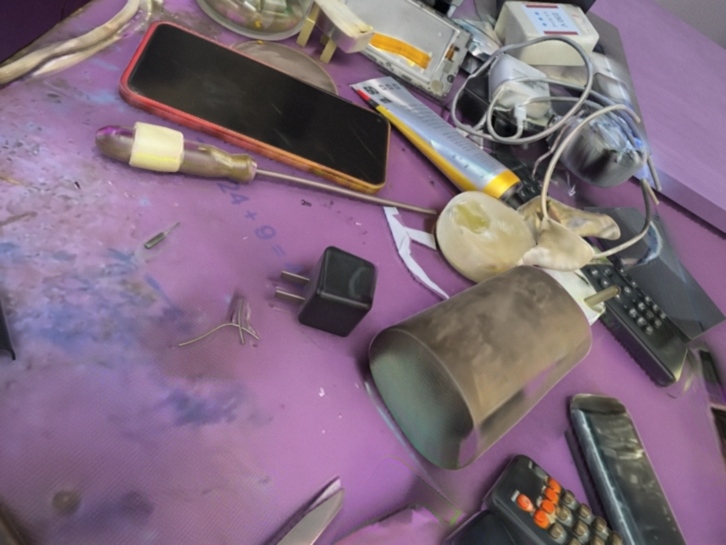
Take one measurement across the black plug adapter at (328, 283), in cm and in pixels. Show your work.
True span ≈ 4.1 cm
Endpoints: (313, 328), (340, 249)
Apparent span = √((340 - 313)² + (328 - 249)²) = 83 px
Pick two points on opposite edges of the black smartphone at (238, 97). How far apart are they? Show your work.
True span ≈ 16.5 cm
Endpoints: (132, 56), (387, 155)
Apparent span = √((387 - 132)² + (155 - 56)²) = 274 px
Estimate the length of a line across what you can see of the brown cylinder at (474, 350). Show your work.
True span ≈ 6.7 cm
Endpoints: (434, 304), (528, 412)
Apparent span = √((528 - 434)² + (412 - 304)²) = 143 px
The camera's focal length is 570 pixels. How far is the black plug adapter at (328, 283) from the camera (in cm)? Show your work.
Depth = focal length × true span / apparent span = 570 × 4.1 / 83 = 28.2 cm
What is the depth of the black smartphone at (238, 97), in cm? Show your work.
Depth = focal length × true span / apparent span = 570 × 16.5 / 274 = 34.3 cm
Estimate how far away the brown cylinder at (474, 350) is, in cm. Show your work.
Depth = focal length × true span / apparent span = 570 × 6.7 / 143 = 26.7 cm
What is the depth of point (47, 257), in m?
0.250
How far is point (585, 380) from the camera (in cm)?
35.3
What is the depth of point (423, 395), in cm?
25.8
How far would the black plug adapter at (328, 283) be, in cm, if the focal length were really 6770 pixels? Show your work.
Depth = focal length × true span / apparent span = 6770 × 4.1 / 83 = 334.4 cm
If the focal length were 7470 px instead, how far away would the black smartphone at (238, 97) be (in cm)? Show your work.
Depth = focal length × true span / apparent span = 7470 × 16.5 / 274 = 449.8 cm
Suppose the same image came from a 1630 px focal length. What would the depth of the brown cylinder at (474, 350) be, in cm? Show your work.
Depth = focal length × true span / apparent span = 1630 × 6.7 / 143 = 76.4 cm
